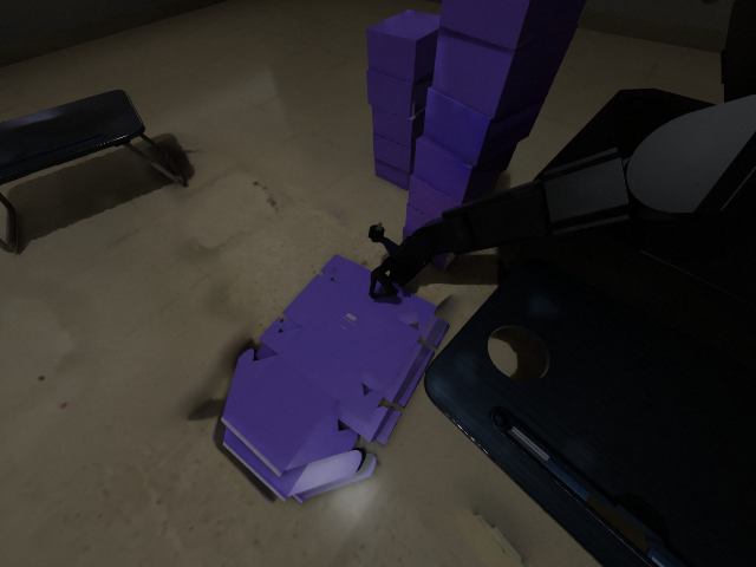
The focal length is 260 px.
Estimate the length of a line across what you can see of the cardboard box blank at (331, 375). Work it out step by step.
Real span ≈ 30.7 cm
Edges: (262, 334), (379, 404)
Span in the image = √((379 - 262)² + (404 - 334)²) = 136 px
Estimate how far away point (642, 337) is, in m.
0.386
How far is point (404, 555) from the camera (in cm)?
41.4
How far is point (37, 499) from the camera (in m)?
0.466
